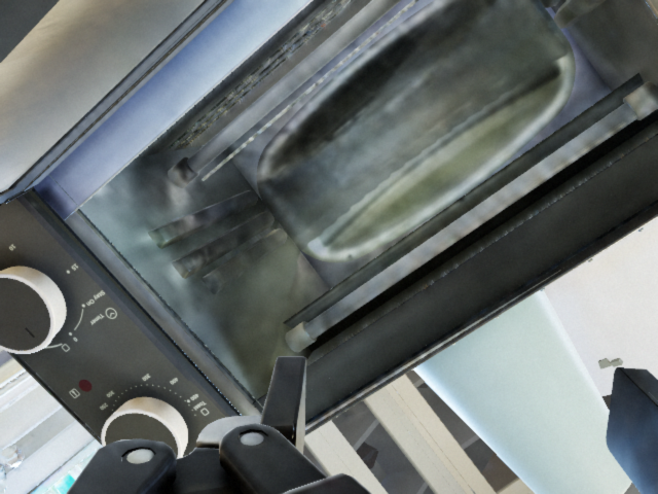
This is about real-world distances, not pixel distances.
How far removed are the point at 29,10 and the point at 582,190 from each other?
0.758ft

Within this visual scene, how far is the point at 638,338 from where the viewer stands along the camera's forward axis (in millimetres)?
1415

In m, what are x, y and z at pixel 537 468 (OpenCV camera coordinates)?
(0.111, 0.118, 0.343)

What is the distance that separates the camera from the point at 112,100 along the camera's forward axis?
0.267 metres

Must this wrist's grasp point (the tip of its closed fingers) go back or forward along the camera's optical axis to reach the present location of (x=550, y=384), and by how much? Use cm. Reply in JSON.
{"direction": "forward", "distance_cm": 16.1}

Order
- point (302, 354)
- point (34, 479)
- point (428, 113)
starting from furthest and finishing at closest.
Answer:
point (34, 479), point (428, 113), point (302, 354)

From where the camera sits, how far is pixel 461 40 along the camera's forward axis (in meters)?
0.469

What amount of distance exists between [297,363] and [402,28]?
1.197 ft

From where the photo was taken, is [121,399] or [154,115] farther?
[121,399]

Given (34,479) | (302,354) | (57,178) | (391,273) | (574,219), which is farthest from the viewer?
(34,479)

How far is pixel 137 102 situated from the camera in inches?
11.44

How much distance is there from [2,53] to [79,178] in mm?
187

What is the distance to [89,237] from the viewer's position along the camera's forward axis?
0.317 metres

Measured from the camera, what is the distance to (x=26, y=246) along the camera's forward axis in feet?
1.026

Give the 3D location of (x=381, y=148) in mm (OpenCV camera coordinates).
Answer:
(41, -77, 505)

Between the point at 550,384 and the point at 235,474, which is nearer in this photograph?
the point at 235,474

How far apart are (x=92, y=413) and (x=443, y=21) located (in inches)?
13.55

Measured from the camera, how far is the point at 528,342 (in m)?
0.326

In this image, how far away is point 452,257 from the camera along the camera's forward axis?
389 mm

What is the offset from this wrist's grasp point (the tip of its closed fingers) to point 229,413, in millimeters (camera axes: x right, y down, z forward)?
(-83, 50, 164)

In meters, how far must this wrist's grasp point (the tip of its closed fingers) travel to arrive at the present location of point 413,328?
0.144

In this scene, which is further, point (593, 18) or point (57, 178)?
point (593, 18)

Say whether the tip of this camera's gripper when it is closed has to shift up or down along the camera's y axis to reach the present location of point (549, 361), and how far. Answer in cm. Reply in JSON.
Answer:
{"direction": "down", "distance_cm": 2.3}

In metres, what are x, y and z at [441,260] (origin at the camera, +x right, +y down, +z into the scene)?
(0.068, 0.008, 0.391)

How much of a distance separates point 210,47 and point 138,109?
44mm

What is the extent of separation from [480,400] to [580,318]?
125.0 cm

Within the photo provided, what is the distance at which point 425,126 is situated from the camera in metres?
0.494
